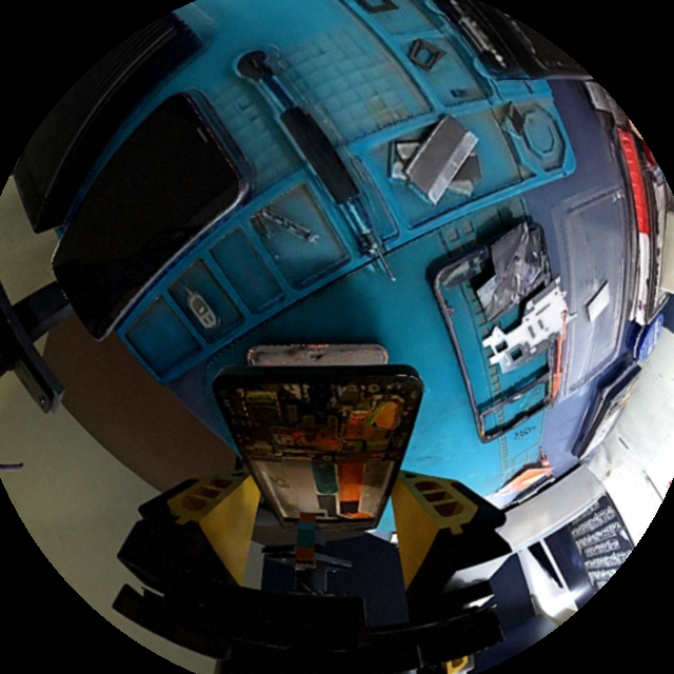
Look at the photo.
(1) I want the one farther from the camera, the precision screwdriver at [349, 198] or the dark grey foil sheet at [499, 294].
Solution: the dark grey foil sheet
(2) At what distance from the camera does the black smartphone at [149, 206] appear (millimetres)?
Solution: around 78 millimetres
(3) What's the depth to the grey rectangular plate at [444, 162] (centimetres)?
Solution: around 7.8 centimetres
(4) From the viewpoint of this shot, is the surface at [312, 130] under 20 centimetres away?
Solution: yes
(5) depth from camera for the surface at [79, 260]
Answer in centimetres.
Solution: around 8.3 centimetres
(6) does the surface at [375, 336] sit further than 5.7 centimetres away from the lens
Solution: yes
